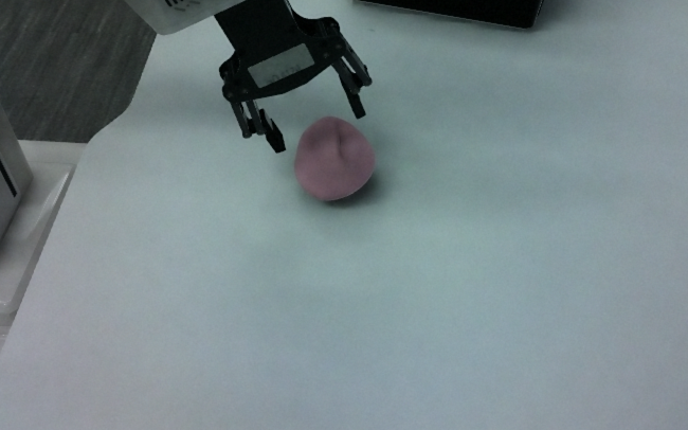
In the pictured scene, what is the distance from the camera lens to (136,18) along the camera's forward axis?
2025 millimetres

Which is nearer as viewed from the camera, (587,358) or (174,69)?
(587,358)

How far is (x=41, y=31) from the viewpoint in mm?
1978

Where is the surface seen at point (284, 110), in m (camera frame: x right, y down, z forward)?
(-0.054, -0.094, 0.637)

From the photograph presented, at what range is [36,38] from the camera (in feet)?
6.414

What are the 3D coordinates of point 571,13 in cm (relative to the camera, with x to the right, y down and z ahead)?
(24.2, -21.5, 74.7)

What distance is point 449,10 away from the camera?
0.721 metres

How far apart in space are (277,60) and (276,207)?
0.435 ft

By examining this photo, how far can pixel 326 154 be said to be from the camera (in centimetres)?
54.2

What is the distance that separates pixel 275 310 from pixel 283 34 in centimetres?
18.8

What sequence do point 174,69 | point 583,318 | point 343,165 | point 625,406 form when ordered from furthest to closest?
1. point 174,69
2. point 343,165
3. point 583,318
4. point 625,406

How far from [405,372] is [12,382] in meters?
0.255

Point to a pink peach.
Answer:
(346, 166)

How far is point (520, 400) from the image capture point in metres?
0.452

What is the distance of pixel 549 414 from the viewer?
44.6cm

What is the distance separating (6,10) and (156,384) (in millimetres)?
1934

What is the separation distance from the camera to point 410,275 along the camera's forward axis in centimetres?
51.7

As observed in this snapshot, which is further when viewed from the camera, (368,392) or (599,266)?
(599,266)
